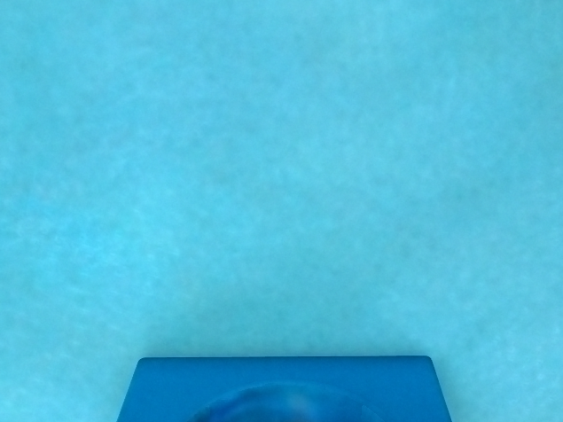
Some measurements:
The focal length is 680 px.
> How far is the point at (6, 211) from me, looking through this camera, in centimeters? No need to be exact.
12 cm.
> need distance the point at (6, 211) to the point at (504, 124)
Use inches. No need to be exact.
3 in.
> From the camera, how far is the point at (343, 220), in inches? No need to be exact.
5 in.
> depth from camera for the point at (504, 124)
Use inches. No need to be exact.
5 in.
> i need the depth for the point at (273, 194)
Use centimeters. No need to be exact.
12 cm.
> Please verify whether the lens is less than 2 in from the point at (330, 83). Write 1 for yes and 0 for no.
0
